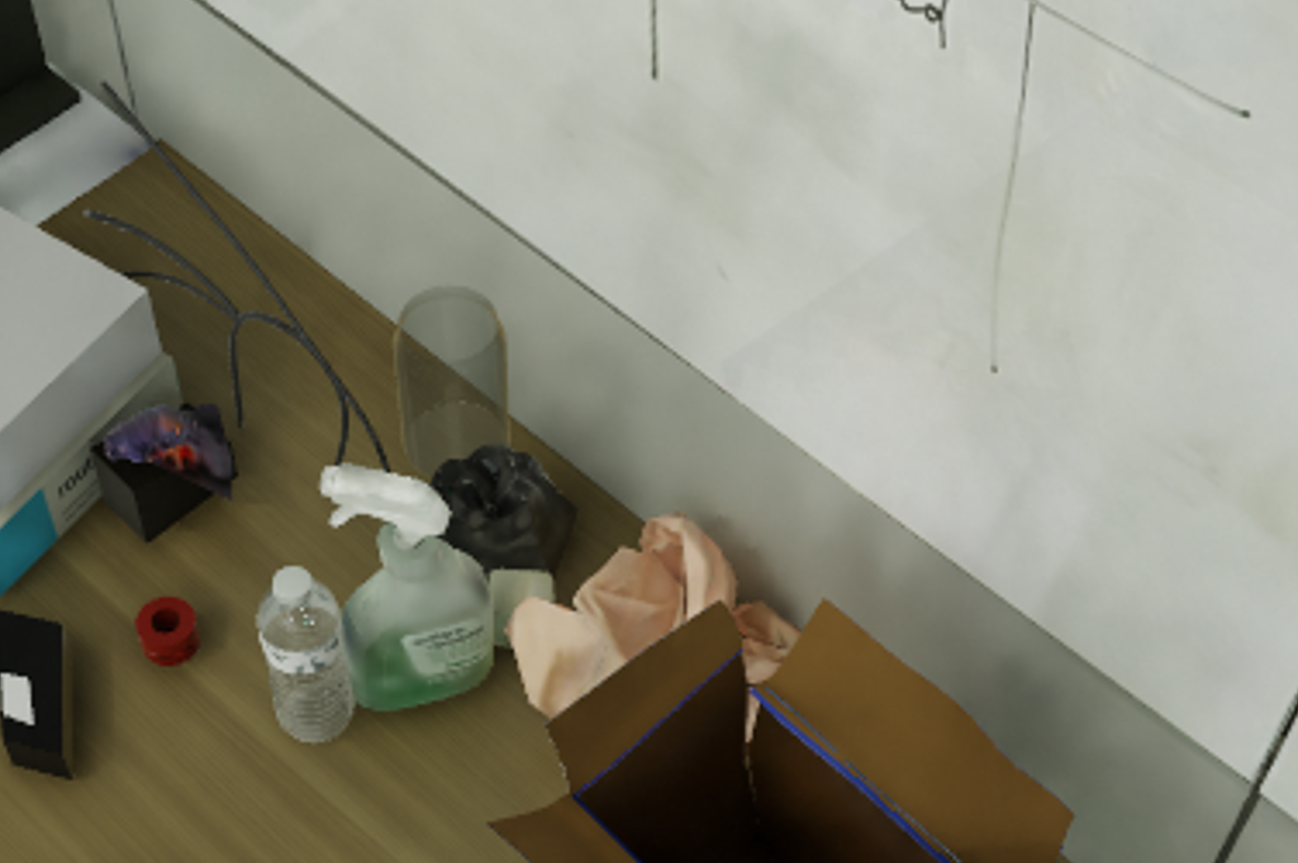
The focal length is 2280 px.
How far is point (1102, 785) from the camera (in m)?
1.620
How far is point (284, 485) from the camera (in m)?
1.935
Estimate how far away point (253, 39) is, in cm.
190.9
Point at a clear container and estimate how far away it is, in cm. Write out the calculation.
Position in the image: (460, 409)
Edges: (397, 382), (506, 378)
Apparent size = √((506 - 397)² + (382 - 378)²) = 109 px
Actual size ≈ 8.9 cm
Depth = focal length · actual size / apparent size = 2280 · 8.9 / 109 = 186.2 cm
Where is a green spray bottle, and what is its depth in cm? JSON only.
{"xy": [436, 640], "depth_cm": 173.0}
